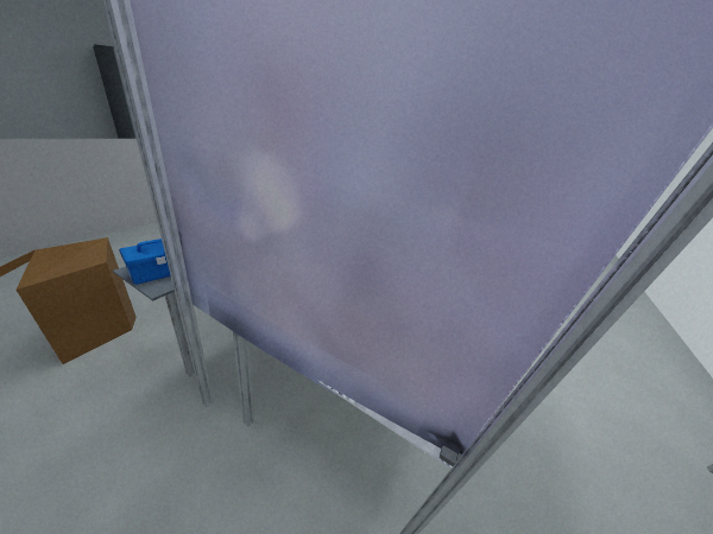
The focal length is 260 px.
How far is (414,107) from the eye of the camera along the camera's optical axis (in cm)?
42.9

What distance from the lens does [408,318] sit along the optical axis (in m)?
0.594

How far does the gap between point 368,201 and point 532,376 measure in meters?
0.410

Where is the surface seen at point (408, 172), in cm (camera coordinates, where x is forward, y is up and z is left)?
(47.2, 16.7, -9.1)

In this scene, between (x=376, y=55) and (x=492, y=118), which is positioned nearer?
(x=492, y=118)

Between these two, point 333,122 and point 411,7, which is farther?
point 333,122

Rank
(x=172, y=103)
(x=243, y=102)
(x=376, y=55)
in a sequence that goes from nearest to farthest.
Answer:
(x=376, y=55), (x=243, y=102), (x=172, y=103)

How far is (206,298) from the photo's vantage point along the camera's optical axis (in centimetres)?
96.5

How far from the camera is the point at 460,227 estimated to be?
0.469 m

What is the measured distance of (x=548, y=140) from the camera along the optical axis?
14.70 inches

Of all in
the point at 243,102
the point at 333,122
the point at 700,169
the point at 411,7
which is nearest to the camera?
the point at 700,169

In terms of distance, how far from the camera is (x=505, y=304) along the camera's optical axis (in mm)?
487

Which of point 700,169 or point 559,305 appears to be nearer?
point 700,169

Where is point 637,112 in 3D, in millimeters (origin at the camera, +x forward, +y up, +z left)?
(328, 186, -337)

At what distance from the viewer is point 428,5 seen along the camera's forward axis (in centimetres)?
37.3

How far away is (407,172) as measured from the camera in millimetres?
473

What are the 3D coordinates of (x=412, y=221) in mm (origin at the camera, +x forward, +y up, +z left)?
(503, 86, -106)

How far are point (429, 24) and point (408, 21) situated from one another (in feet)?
0.106

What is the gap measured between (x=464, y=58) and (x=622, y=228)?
323 millimetres

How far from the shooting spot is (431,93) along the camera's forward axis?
41.1cm

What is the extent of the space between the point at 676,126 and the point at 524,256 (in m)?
0.216

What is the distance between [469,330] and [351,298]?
27.0 cm

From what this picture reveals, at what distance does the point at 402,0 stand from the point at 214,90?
1.422 ft
